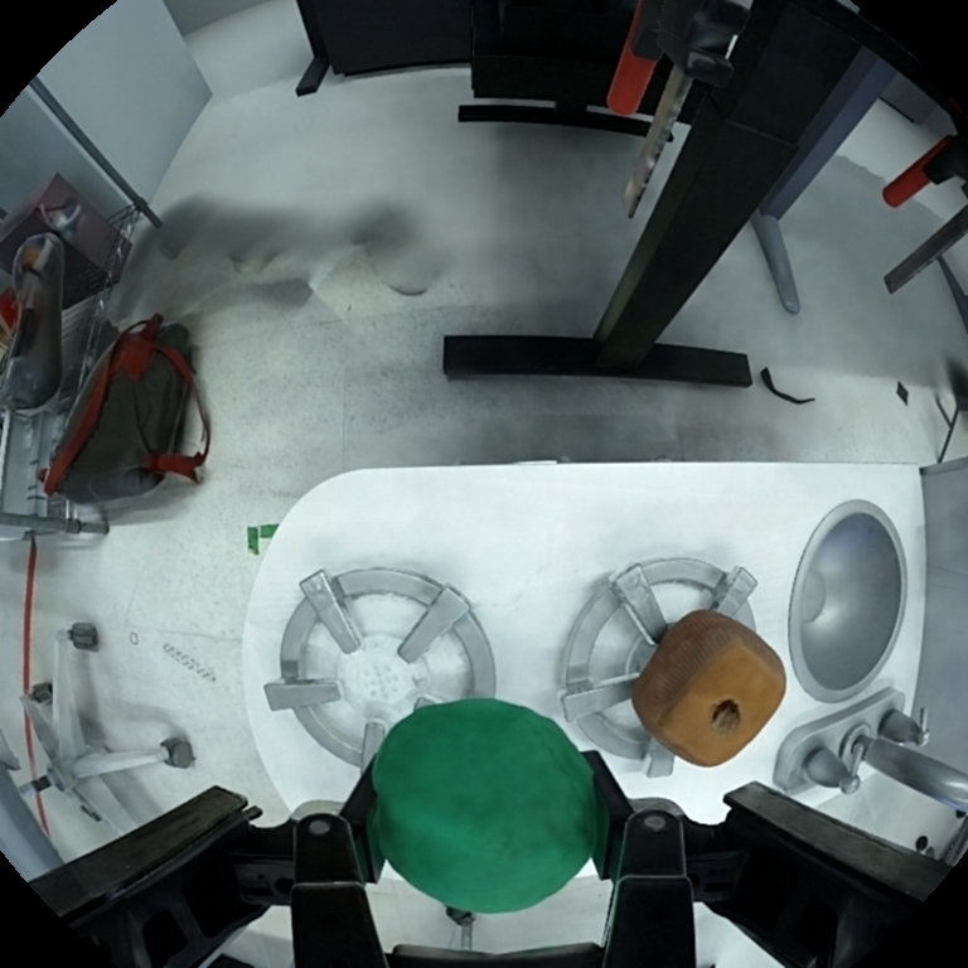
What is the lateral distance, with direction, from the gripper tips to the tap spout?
Just about 0.223 metres right.
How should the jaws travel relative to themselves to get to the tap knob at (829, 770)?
0.242 metres right, 0.103 metres down and 0.082 metres forward in the hand's frame.
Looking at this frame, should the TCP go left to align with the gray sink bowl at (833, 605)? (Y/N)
N
